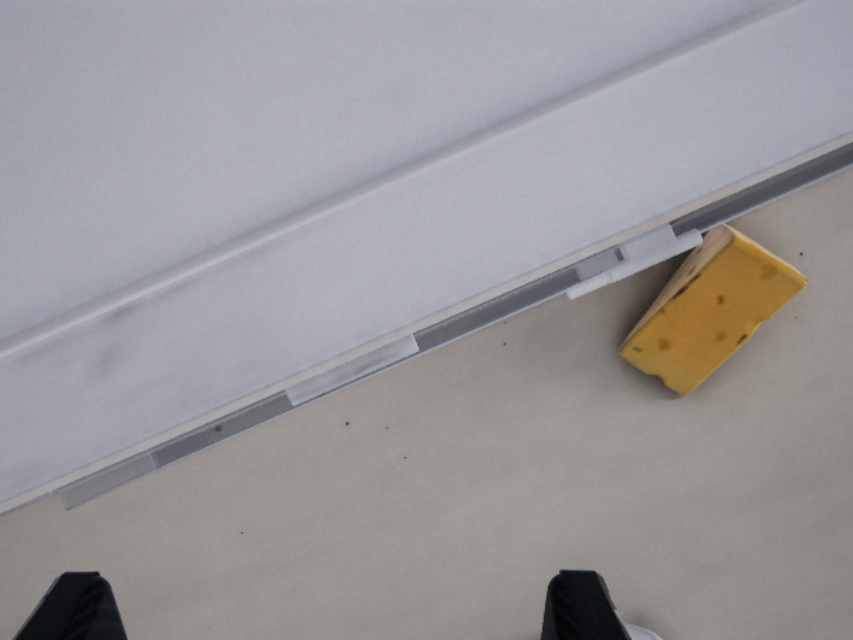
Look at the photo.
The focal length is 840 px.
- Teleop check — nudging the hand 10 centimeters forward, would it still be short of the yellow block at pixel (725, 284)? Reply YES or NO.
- YES
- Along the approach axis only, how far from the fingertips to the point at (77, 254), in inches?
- about 1.8 inches
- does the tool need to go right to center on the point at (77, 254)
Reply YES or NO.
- NO
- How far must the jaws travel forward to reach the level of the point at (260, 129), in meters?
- about 0.055 meters
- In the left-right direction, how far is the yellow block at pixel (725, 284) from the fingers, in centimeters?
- right by 12.7 centimeters
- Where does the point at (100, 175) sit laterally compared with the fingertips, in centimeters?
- left by 3.6 centimeters
